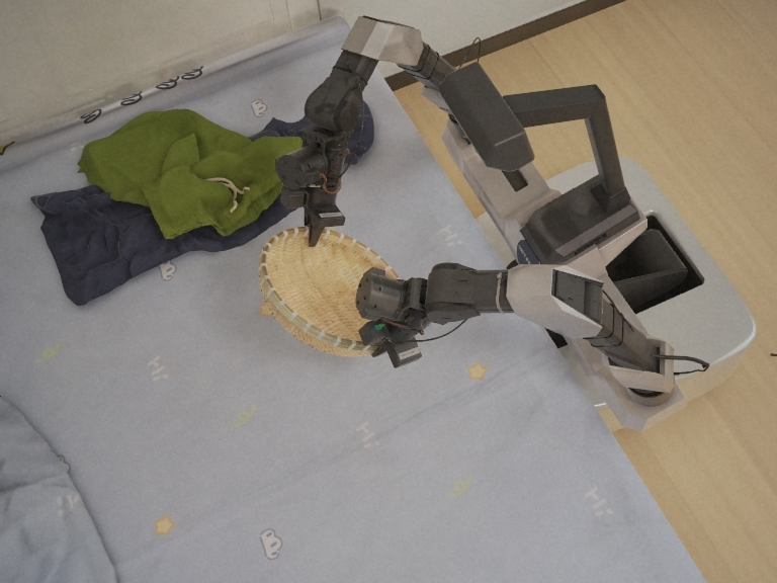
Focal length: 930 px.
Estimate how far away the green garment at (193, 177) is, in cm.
208.3
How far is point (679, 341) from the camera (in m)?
1.98
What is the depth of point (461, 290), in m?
1.29
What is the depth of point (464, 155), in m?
1.95
